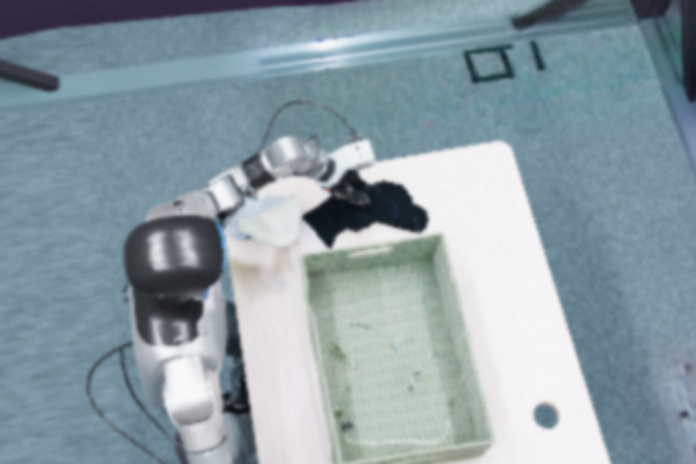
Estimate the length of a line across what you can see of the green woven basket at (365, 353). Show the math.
True size ≈ 27.1 cm
Opposite edges: (317, 368), (470, 341)
Apparent size = √((470 - 317)² + (368 - 341)²) = 155 px
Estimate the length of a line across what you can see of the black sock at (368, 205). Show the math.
True size ≈ 14.5 cm
Opposite edges: (340, 207), (414, 204)
Apparent size = √((414 - 340)² + (207 - 204)²) = 74 px
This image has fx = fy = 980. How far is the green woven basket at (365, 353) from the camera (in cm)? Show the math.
Depth = focal length · true size / apparent size = 980 · 27.1 / 155 = 171.3 cm
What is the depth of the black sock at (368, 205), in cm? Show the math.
Depth = focal length · true size / apparent size = 980 · 14.5 / 74 = 192.0 cm
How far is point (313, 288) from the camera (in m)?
1.847
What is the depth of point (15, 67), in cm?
282.1
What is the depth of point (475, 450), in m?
1.649
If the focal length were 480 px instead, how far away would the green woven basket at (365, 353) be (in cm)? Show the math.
Depth = focal length · true size / apparent size = 480 · 27.1 / 155 = 83.9 cm
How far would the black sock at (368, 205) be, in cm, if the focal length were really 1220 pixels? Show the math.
Depth = focal length · true size / apparent size = 1220 · 14.5 / 74 = 239.1 cm
